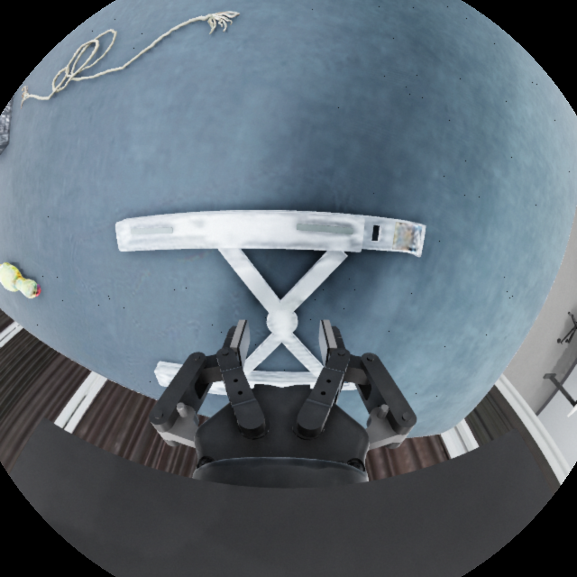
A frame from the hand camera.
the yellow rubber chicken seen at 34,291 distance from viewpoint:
192 mm
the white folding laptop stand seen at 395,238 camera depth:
183 mm
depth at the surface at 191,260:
196 mm
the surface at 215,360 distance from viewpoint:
141 mm
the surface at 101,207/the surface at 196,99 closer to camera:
The surface at 196,99
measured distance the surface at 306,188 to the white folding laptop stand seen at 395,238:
87 mm
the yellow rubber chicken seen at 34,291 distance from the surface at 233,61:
386 mm
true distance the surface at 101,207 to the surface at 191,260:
118 mm
